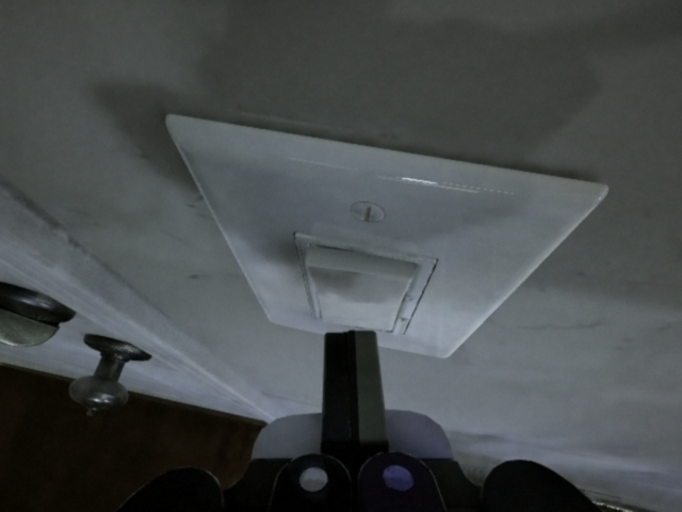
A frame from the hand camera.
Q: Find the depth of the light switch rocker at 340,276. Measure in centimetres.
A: It's 11cm away.
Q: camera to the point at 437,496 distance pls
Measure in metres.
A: It's roughly 0.07m from the lens.
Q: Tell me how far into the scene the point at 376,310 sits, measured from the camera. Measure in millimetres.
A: Approximately 139mm.
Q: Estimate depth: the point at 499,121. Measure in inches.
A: Close to 3in.
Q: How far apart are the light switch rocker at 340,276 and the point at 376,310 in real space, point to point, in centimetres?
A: Close to 3cm.
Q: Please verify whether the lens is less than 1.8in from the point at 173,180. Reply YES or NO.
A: NO
